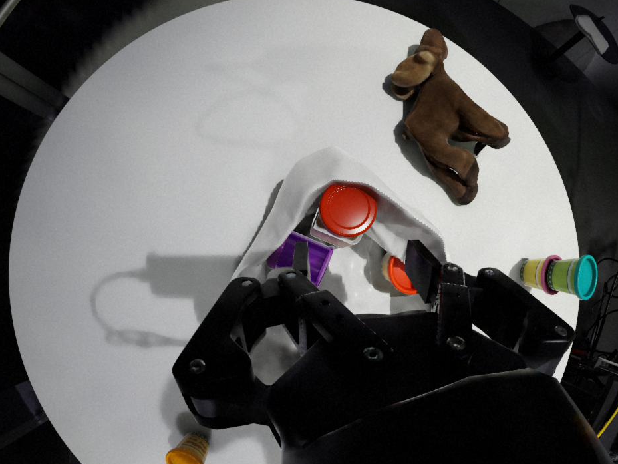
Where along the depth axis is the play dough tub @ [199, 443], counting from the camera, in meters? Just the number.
0.274

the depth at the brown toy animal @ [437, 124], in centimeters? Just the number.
28.3

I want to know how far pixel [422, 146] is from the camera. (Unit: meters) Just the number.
0.287

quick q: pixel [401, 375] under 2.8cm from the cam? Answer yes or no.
No.

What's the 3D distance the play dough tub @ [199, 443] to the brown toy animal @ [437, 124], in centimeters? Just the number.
48.3

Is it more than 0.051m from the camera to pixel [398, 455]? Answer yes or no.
No.

